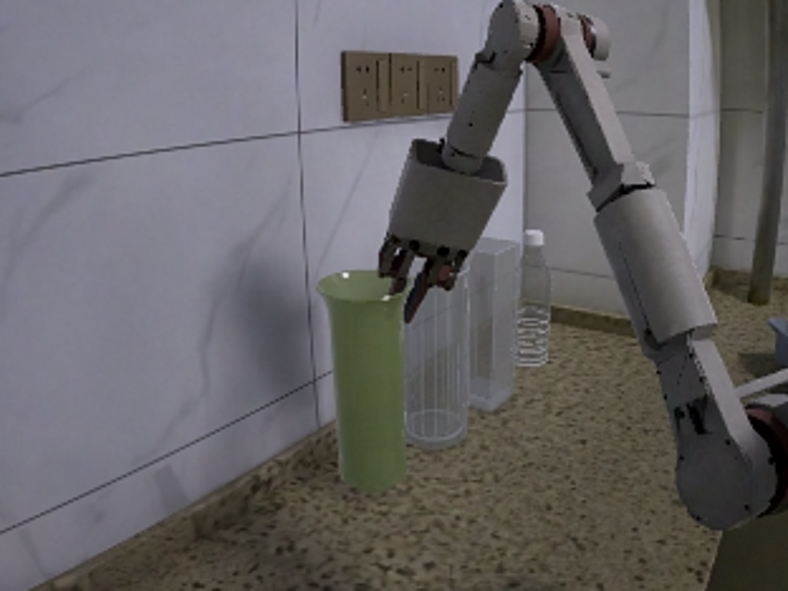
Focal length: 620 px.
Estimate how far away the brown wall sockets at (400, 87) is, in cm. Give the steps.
Physical size ~ 8.2 cm
Endpoints: (400, 53), (400, 115)
Size in pixels = 115 - 53 = 62 px
Distance from the camera = focal length * physical size / size in pixels = 620 * 8.2 / 62 = 82.0 cm
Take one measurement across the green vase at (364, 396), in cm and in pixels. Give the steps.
Physical size ~ 24.6 cm
Endpoints: (364, 270), (364, 489)
Size in pixels = 489 - 270 = 219 px
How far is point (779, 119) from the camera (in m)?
1.109
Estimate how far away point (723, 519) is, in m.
0.298
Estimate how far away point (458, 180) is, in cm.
52.1
